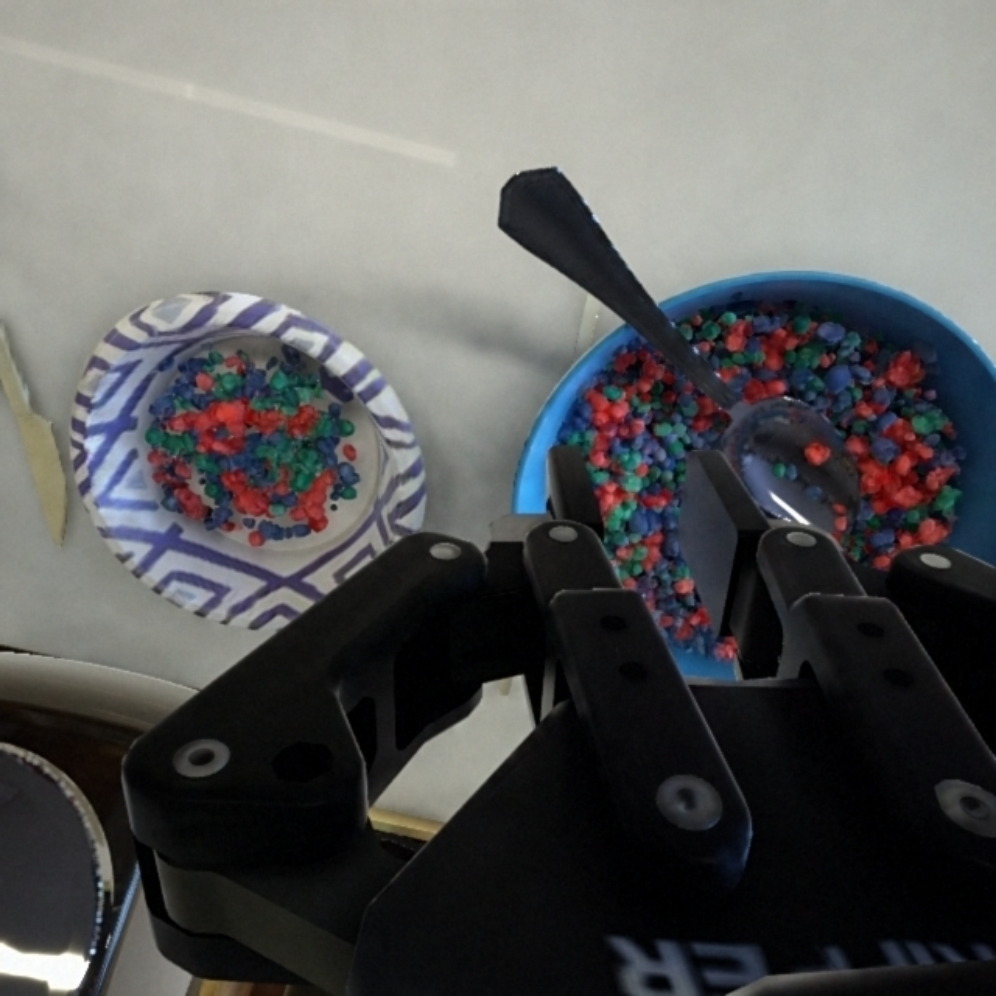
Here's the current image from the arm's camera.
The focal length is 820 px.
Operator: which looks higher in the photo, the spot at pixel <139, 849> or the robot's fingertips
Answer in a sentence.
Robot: In the photo, the robot's fingertips appear higher than the spot at pixel <139, 849>.
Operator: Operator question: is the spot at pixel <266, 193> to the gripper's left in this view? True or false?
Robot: true
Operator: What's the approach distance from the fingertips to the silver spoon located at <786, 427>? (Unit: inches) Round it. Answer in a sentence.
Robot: Depth-wise, along the approach, the silver spoon located at <786, 427> lies in front of the fingers by 5 in.
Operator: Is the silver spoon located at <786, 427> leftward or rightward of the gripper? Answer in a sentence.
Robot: To reach the silver spoon located at <786, 427>, the hand has to go right.
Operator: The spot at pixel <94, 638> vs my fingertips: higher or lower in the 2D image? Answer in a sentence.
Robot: The spot at pixel <94, 638> is lower in the 2D image.
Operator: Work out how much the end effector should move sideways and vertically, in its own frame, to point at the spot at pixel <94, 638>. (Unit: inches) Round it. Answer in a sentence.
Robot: The alignment correction needed for the spot at pixel <94, 638> in the tool frame is 9 in left and 7 in down.
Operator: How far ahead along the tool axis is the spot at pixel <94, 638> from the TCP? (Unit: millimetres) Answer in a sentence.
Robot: Counting only the direction the gripper points, the spot at pixel <94, 638> is ahead of the jaw tips by 192 mm.
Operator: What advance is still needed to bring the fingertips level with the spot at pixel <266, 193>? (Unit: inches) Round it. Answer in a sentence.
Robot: Counting only the direction the gripper points, the spot at pixel <266, 193> is ahead of the jaw tips by 7 in.
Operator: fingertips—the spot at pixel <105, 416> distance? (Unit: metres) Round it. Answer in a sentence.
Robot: Measured from the fingertips, the spot at pixel <105, 416> is 0.25 m away.
